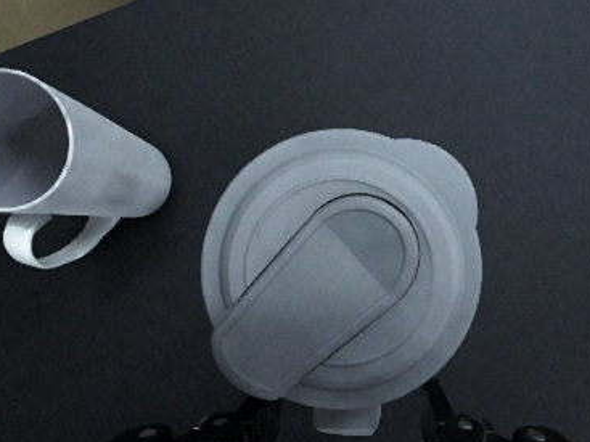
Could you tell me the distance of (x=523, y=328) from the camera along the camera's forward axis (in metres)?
0.30

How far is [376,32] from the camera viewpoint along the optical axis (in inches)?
13.69

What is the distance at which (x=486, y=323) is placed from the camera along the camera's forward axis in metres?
0.31

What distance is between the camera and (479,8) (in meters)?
0.33

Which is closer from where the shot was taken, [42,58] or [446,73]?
[446,73]

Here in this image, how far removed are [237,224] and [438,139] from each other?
274 millimetres

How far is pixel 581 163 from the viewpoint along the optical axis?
0.30m

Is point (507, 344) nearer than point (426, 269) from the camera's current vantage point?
No

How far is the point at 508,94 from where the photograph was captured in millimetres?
320

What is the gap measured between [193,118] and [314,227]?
0.30 meters

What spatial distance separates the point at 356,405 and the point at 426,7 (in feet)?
1.18

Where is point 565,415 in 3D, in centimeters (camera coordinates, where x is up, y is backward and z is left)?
(-18.5, -28.9, -25.7)

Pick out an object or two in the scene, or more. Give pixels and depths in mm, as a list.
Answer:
- light grey lid (381,246): 102 mm
- white mug (0,155): 305 mm

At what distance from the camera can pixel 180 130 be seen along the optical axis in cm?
37.8

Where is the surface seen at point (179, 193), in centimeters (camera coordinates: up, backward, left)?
(2.2, -37.5, 10.0)

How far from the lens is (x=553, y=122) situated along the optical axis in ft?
1.01

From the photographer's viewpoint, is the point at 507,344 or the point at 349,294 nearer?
the point at 349,294

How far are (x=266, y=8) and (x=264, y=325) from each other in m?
0.34
